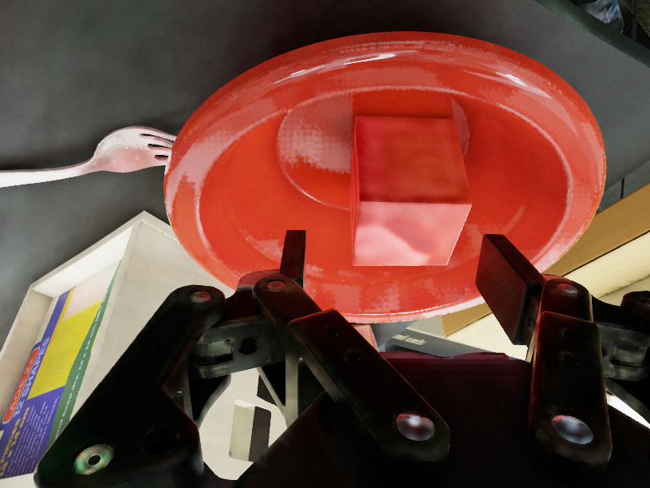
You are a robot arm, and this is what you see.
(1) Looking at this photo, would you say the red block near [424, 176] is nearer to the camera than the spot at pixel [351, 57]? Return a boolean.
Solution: False
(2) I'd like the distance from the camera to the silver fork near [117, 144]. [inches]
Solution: About 8.7 in
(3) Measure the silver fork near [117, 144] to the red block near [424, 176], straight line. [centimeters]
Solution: About 14.5 cm
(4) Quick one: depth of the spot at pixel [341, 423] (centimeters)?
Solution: About 8.2 cm
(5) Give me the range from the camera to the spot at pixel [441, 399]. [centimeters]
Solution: About 8.7 cm
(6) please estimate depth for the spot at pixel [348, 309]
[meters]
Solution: About 0.256 m
